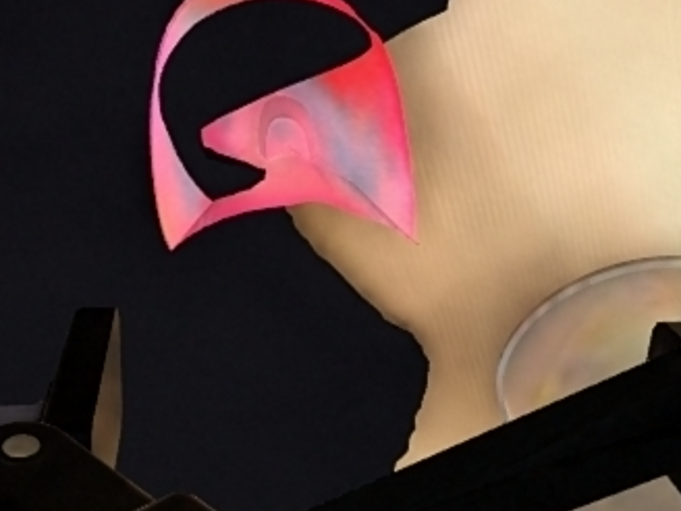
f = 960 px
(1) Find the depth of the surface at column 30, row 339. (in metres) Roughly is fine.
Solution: approximately 0.31 m
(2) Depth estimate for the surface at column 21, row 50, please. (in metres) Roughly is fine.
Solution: approximately 0.23 m
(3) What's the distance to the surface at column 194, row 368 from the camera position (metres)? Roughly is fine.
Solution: approximately 0.32 m
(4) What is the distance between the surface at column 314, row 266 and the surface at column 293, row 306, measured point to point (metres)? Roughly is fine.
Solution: approximately 0.02 m
